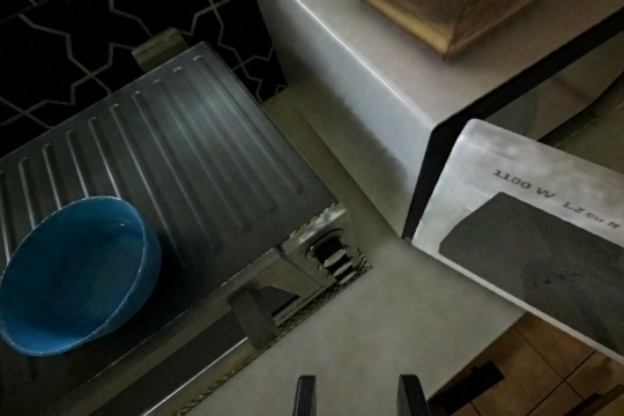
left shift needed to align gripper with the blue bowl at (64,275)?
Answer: Yep.
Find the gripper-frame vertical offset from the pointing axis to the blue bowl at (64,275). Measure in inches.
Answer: 1.2 inches down.
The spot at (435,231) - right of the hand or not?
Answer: Yep.
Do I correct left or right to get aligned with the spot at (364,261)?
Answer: Right.
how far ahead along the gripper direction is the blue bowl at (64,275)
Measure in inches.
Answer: 4.9 inches.
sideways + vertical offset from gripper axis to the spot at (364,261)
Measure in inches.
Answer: 1.5 inches to the right and 5.6 inches down.
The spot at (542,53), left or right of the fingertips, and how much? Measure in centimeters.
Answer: 15.1 centimeters to the right.
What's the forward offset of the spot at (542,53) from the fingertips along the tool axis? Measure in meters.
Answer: 0.164 meters.
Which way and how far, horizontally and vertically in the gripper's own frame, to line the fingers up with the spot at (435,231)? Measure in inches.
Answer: 4.3 inches to the right and 1.3 inches down.
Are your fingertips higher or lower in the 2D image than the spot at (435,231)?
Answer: Lower.
